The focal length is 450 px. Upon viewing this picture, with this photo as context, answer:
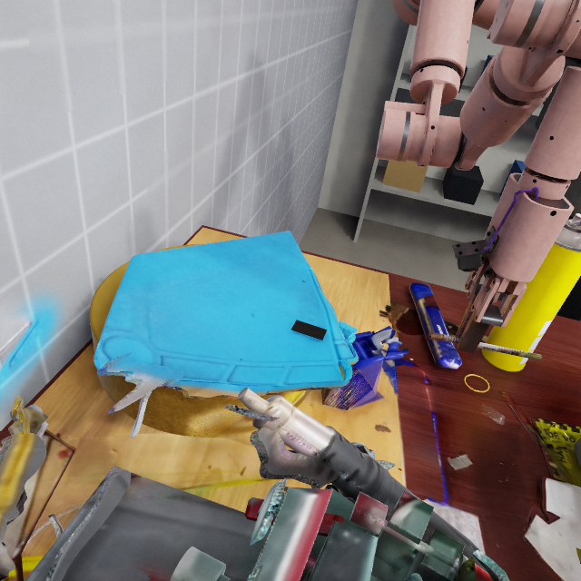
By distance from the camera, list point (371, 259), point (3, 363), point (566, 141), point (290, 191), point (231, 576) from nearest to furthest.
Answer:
1. point (231, 576)
2. point (566, 141)
3. point (3, 363)
4. point (290, 191)
5. point (371, 259)

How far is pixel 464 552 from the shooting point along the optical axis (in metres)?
0.300

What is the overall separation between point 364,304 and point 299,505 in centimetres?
56.3

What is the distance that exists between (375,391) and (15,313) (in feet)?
1.340

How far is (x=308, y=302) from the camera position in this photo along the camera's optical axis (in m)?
0.572

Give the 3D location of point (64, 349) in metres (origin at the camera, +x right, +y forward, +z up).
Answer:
(-0.273, 0.540, -0.072)

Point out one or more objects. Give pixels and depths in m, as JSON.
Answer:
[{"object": "flat black rectangular block", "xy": [297, 326], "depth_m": 0.528}, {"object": "bright blue sheet", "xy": [158, 306], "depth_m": 0.487}]

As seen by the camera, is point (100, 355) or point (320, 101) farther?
point (320, 101)

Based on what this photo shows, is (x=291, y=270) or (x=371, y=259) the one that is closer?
(x=291, y=270)

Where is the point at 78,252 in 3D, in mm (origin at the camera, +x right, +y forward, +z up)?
(-245, 516, 44)

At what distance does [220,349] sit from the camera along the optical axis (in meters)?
0.474

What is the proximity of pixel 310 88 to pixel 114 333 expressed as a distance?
4.719 feet

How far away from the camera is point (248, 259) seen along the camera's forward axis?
24.24 inches

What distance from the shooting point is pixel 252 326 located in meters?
0.516

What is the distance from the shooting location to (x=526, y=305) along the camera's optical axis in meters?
0.603

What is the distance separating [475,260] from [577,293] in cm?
59.0

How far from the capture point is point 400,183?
7.715 ft

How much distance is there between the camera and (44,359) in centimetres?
50.5
